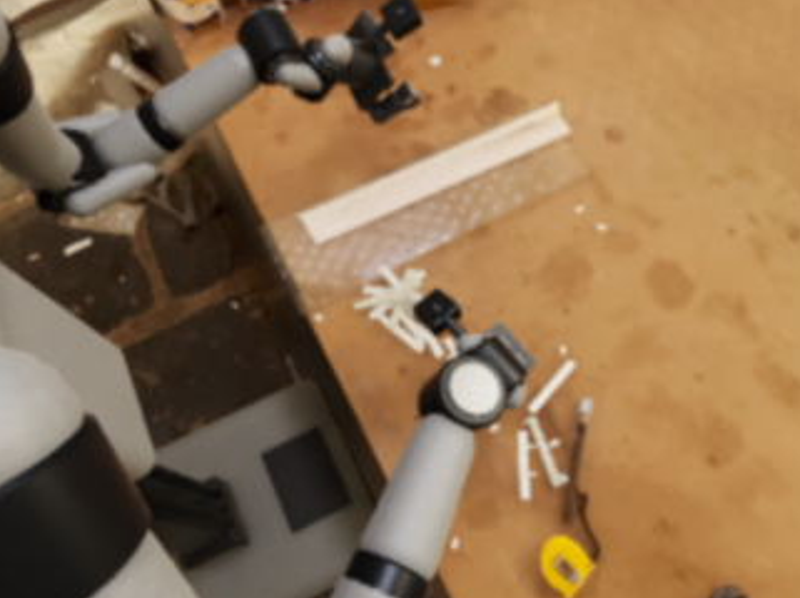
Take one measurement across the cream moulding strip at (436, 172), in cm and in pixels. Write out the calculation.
True size ~ 45.6 cm
Edge pixels: (306, 230), (562, 118)
Size in pixels = sqrt((562 - 306)**2 + (230 - 118)**2) = 279 px
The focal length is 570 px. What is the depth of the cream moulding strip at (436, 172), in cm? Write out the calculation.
Depth = focal length * true size / size in pixels = 570 * 45.6 / 279 = 93.2 cm
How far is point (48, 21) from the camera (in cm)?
107.7
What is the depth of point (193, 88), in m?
0.65
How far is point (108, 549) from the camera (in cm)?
24.6
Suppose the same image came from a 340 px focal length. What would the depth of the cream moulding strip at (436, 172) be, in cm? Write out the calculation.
Depth = focal length * true size / size in pixels = 340 * 45.6 / 279 = 55.6 cm
